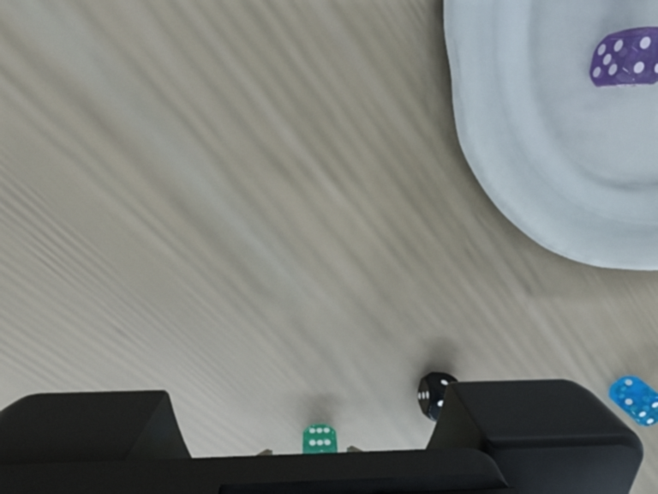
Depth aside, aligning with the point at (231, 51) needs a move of 0.8 inches left and 5.8 inches up.
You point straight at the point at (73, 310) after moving 3.3 inches left and 2.5 inches up.
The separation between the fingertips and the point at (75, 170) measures 5.3 inches.
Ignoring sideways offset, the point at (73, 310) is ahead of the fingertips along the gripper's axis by 0.5 inches.
